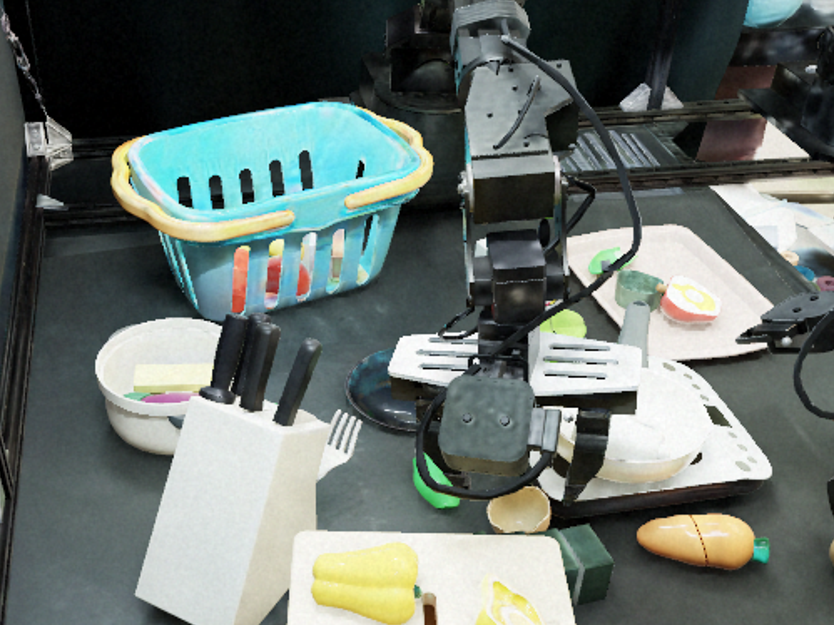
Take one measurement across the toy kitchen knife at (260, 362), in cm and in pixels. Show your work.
Actual size ≈ 5.6 cm
Opposite edges: (250, 412), (269, 324)
Apparent size = √((269 - 250)² + (412 - 324)²) = 90 px
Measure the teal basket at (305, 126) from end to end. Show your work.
Actual size ≈ 24.7 cm
Opposite edges: (158, 234), (432, 171)
Apparent size = √((432 - 158)² + (234 - 171)²) = 281 px
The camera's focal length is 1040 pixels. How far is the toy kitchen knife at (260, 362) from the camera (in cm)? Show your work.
Distance = focal length × actual size / apparent size = 1040 × 5.6 / 90 = 64.7 cm
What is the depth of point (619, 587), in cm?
70.9
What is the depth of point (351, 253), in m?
0.955
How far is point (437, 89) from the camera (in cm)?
109.3
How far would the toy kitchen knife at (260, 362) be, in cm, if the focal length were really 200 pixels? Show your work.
Distance = focal length × actual size / apparent size = 200 × 5.6 / 90 = 12.4 cm
